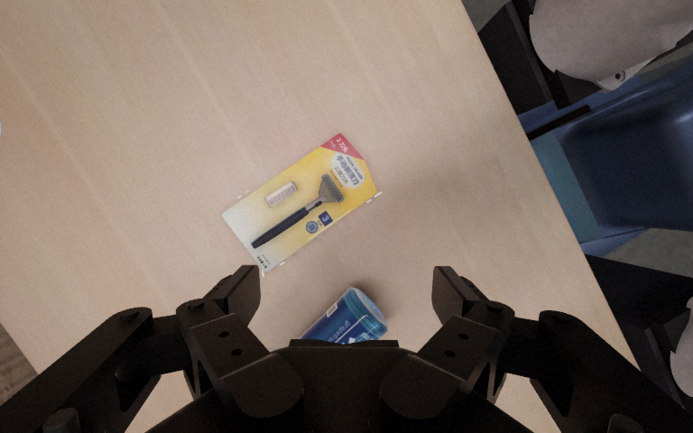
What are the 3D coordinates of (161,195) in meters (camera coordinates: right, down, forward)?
(-0.228, -0.026, 0.363)

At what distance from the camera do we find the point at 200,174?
36.5 cm

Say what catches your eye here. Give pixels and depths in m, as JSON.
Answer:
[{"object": "yellow blister pack", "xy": [335, 175], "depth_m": 0.375}]

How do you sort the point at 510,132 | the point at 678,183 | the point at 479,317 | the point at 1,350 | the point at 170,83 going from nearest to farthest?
the point at 479,317, the point at 170,83, the point at 510,132, the point at 678,183, the point at 1,350

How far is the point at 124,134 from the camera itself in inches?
13.99

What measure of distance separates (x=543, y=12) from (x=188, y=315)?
47.4 centimetres

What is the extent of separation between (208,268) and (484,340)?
367mm

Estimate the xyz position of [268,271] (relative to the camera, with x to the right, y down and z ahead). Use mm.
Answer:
(-100, 70, 377)

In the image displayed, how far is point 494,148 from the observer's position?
1.284ft

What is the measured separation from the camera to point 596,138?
49.6 cm

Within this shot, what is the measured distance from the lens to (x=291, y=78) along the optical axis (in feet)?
1.20

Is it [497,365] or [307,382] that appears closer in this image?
[307,382]

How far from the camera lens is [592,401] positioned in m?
0.07

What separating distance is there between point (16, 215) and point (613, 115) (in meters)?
0.86

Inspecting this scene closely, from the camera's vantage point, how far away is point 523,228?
1.320 ft

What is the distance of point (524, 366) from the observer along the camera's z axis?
0.307 feet

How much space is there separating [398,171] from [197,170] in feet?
0.83
